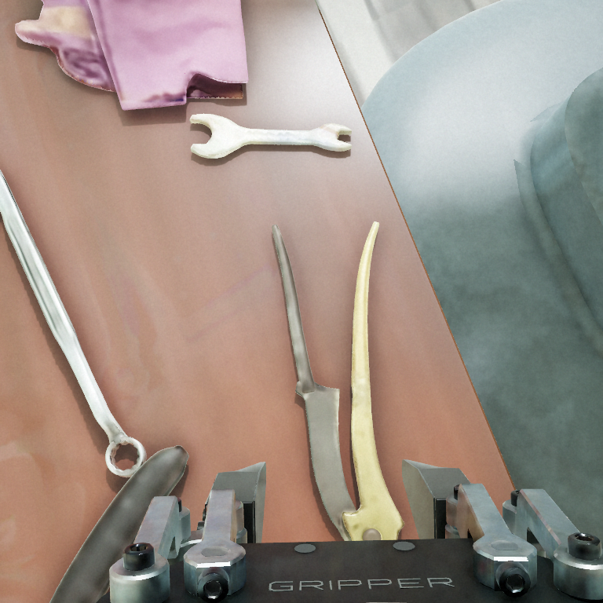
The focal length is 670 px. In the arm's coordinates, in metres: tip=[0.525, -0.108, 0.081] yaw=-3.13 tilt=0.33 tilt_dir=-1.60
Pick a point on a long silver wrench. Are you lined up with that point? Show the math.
Long silver wrench: at (66, 327)
Where the gripper would land: (326, 474)
Offset right in the image ≈ -0.116 m
Offset up in the image ≈ 0.067 m
Image right, in the arm's axes = (cos(yaw), sin(yaw)) = (cos(-3.13), sin(-3.13)) = (-1.000, -0.012)
Image up, in the arm's axes = (-sin(yaw), cos(yaw)) = (0.012, -1.000)
Move = offset right × image right + offset up × image up = -0.116 × (-1.000, -0.012) + 0.067 × (0.012, -1.000) = (0.117, -0.066) m
Goal = tip + move = (0.525, -0.108) + (0.117, -0.066) = (0.642, -0.174) m
Distance to move = √(0.117² + (-0.066)²) = 0.134 m
Lined up (within 0.02 m)? 0.134 ≥ 0.02, so no
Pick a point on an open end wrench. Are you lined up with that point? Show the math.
Open end wrench: at (231, 133)
Where the gripper would land: (326, 474)
Offset right in the image ≈ -0.043 m
Offset up in the image ≈ 0.171 m
Image right, in the arm's axes = (cos(yaw), sin(yaw)) = (cos(-3.13), sin(-3.13)) = (-1.000, -0.012)
Image up, in the arm's axes = (-sin(yaw), cos(yaw)) = (0.012, -1.000)
Move = offset right × image right + offset up × image up = -0.043 × (-1.000, -0.012) + 0.171 × (0.012, -1.000) = (0.045, -0.170) m
Goal = tip + move = (0.525, -0.108) + (0.045, -0.170) = (0.570, -0.278) m
Distance to move = √(0.045² + (-0.170)²) = 0.176 m
Lined up (within 0.02 m)? 0.176 ≥ 0.02, so no
